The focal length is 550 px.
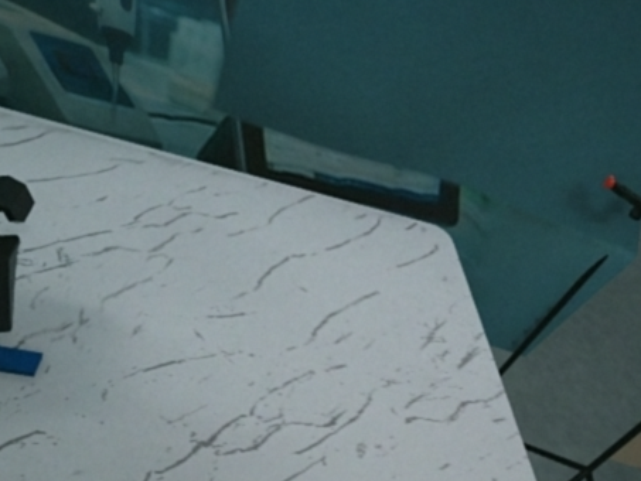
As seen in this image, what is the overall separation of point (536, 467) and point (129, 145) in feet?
4.573

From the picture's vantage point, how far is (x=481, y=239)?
1070 mm

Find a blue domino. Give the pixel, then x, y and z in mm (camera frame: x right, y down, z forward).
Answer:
(7, 364), at (-241, 96, 440)

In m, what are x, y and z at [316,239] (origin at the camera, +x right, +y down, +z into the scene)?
(-0.004, -0.001, 0.698)

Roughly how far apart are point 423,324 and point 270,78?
0.433 metres

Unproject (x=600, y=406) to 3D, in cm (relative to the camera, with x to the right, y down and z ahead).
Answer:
(94.9, 56.3, 178.9)

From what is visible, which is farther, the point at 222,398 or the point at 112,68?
the point at 112,68

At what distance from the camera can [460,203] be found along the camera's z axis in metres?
1.019

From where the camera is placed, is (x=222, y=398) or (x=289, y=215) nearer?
(x=222, y=398)

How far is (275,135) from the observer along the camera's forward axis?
908mm

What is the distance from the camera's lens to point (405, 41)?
784 millimetres

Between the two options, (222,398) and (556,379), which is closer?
(222,398)

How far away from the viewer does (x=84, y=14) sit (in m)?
0.775

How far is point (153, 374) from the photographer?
48.1 cm

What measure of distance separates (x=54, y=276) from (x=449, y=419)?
0.406 metres

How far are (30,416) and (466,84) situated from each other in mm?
717

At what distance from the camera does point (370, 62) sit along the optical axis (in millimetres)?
804

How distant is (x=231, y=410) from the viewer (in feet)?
1.568
